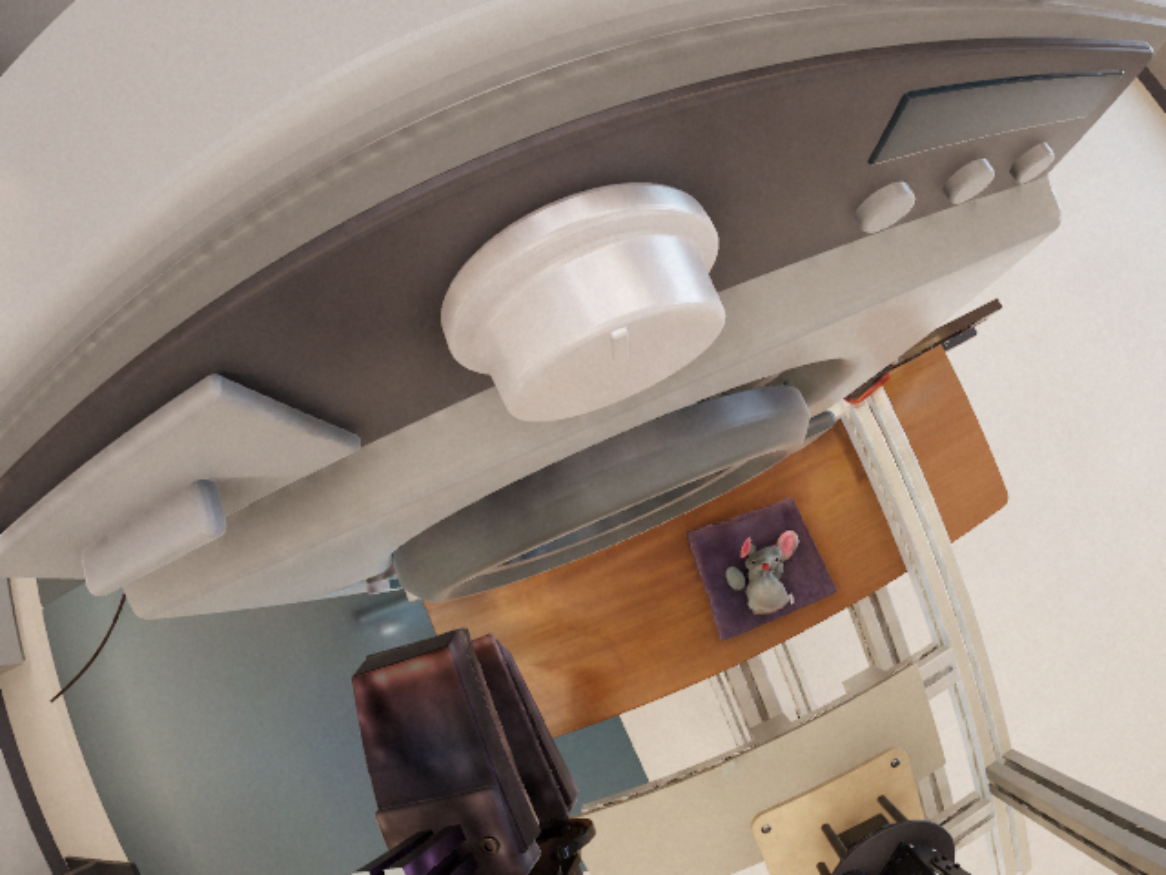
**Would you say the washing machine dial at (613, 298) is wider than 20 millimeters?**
yep

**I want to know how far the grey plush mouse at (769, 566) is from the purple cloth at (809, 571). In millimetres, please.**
67 millimeters

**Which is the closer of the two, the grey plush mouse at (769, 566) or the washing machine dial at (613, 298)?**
the washing machine dial

